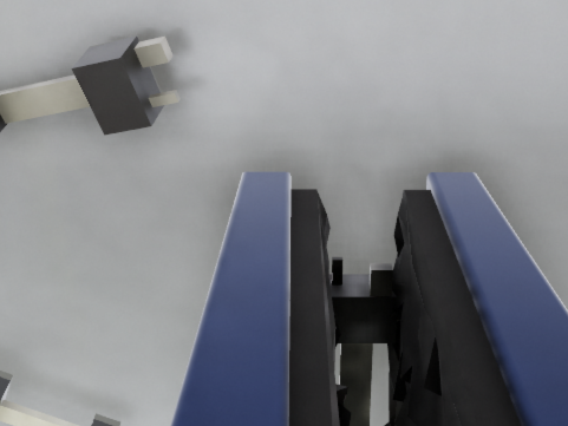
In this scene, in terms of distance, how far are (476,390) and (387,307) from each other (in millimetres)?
24

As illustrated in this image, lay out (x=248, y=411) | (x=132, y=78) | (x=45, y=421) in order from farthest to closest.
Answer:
(x=45, y=421) → (x=132, y=78) → (x=248, y=411)

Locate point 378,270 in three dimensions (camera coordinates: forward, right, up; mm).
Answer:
(64, 7, -4)

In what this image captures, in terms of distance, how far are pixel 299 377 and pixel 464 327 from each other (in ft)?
0.033

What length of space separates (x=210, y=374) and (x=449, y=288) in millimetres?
16

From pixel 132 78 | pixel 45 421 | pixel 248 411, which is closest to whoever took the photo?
pixel 248 411

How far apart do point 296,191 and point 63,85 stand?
0.78 inches

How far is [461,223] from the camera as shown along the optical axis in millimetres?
57

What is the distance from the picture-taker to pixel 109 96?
0.064 meters

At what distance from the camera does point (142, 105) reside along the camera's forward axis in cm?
6.4

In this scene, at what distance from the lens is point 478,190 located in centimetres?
6.2

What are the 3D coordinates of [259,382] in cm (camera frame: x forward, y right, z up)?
(4.1, -0.1, -0.8)

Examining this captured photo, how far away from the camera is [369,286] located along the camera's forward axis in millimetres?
66

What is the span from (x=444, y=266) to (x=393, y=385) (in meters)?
0.018

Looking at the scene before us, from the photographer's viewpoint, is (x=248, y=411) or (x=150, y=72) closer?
(x=248, y=411)

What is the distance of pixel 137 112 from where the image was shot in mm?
65

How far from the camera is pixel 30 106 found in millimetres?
69

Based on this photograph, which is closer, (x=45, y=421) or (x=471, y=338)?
(x=471, y=338)

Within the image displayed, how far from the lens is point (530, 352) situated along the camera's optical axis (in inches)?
1.68

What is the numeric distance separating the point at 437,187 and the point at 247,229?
1.5 centimetres

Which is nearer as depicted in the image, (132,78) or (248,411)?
(248,411)

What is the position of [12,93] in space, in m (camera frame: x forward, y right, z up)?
(0.068, -0.021, 0.009)

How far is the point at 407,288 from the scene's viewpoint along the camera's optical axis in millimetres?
60
